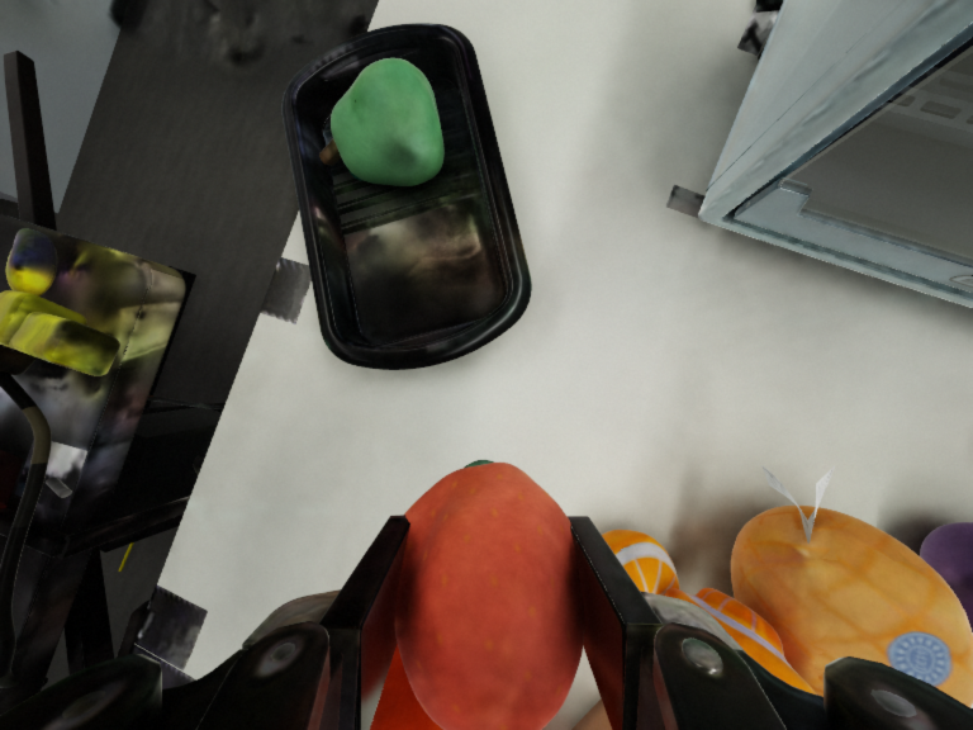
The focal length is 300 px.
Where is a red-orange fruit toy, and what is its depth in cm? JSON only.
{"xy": [471, 557], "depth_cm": 6.0}
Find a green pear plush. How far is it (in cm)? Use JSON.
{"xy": [397, 136], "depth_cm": 20.1}
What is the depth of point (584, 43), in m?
0.237
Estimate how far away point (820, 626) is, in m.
0.136
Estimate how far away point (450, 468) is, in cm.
22.6
